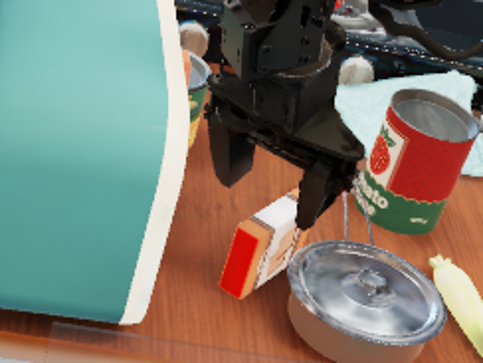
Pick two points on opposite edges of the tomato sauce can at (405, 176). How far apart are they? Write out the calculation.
Actual size ≈ 10.6 cm
Edge pixels: (380, 228), (446, 95)
Size in the image = sqrt((446 - 380)^2 + (228 - 95)^2) = 148 px
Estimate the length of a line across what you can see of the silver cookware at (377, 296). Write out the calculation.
Actual size ≈ 10.1 cm
Edge pixels: (289, 261), (445, 324)
Size in the image = sqrt((445 - 289)^2 + (324 - 261)^2) = 168 px
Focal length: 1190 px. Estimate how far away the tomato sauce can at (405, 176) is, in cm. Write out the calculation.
Distance from the camera = focal length * actual size / size in the image = 1190 * 10.6 / 148 = 85.2 cm
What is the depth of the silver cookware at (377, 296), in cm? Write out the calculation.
Distance from the camera = focal length * actual size / size in the image = 1190 * 10.1 / 168 = 71.5 cm
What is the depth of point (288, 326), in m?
0.733
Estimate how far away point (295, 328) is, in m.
0.726
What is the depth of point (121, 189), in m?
0.604
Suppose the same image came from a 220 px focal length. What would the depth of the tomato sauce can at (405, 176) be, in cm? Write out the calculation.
Distance from the camera = focal length * actual size / size in the image = 220 * 10.6 / 148 = 15.8 cm
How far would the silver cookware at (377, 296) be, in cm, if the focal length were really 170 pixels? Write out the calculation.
Distance from the camera = focal length * actual size / size in the image = 170 * 10.1 / 168 = 10.2 cm
